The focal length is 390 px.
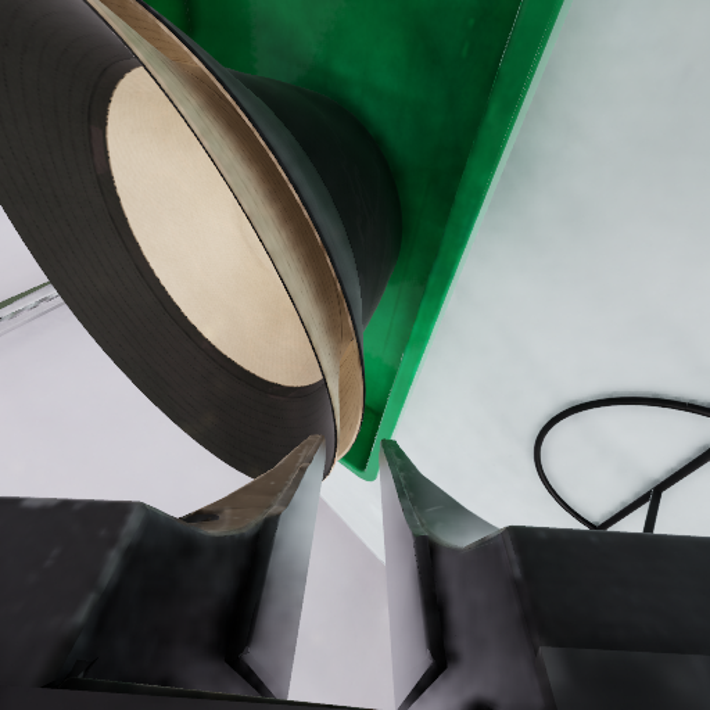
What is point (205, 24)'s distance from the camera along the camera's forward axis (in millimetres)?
242

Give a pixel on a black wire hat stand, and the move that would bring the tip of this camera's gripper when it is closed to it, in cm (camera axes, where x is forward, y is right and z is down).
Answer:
[641,401], offset (7.3, 15.8, -0.3)

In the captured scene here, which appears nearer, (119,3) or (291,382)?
(119,3)

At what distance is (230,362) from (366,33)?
0.211 m

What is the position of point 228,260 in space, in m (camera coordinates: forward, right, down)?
(0.301, -0.099, -0.074)

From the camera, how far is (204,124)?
96mm

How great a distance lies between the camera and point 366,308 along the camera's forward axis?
0.195 m

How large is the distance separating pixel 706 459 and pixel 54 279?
407mm

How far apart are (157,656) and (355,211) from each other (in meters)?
0.167

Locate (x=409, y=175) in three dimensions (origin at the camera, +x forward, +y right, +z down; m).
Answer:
(0.219, 0.031, -0.102)

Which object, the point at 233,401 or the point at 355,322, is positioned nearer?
the point at 355,322

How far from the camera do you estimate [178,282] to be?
0.285m

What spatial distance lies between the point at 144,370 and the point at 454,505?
0.879 ft

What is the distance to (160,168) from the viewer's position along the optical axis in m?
0.245

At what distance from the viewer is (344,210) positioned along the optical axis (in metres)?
0.165

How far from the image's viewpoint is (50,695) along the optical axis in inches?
0.89

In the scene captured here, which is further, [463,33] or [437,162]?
[437,162]

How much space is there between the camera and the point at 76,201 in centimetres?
23.5
